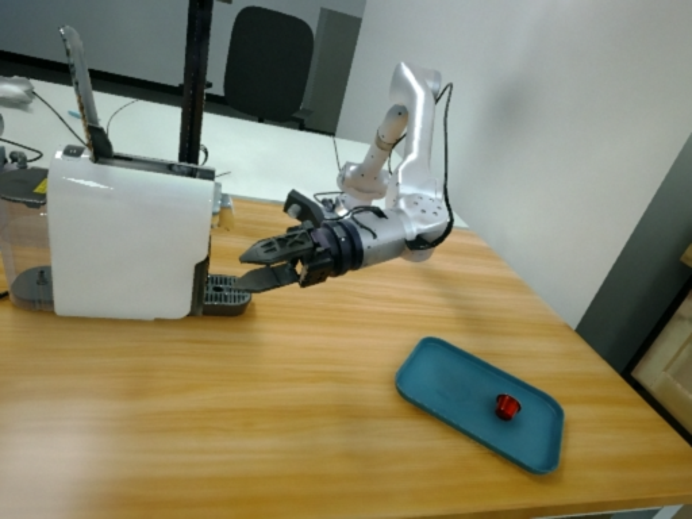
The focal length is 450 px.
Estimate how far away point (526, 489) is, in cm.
55.1
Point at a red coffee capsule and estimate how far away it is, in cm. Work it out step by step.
Location: (506, 407)
Endpoints: (496, 416), (514, 397)
Size in pixels = √((514 − 496)² + (416 − 397)²) = 26 px
True size ≈ 3.8 cm
Distance from the camera = focal length × true size ÷ size in pixels = 450 × 3.8 ÷ 26 = 65.8 cm
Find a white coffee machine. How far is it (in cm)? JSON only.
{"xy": [99, 193], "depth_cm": 54.6}
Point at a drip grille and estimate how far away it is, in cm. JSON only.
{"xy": [227, 281], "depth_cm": 73.3}
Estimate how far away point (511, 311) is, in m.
0.937
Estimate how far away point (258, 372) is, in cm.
61.2
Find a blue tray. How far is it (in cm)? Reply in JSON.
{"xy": [433, 385], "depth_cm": 67.1}
